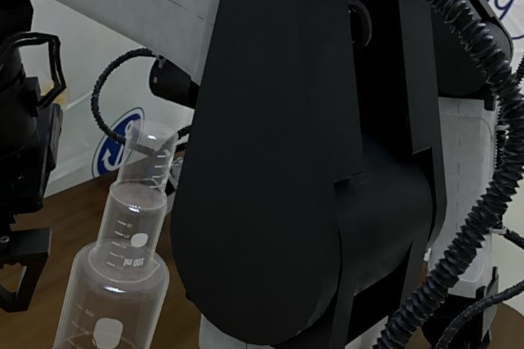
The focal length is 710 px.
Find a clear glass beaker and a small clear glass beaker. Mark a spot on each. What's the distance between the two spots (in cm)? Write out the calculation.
Clear glass beaker: at (121, 225), depth ~ 59.4 cm
Small clear glass beaker: at (139, 188), depth ~ 58.7 cm
Difference across the image ~ 3.7 cm
Depth difference = 59.4 - 58.7 = 0.7 cm
Distance = sqrt(difference across the image**2 + depth difference**2) = sqrt(3.7**2 + 0.7**2) = 3.8 cm
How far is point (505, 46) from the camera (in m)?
0.660
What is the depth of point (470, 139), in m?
0.654
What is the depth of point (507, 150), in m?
0.231
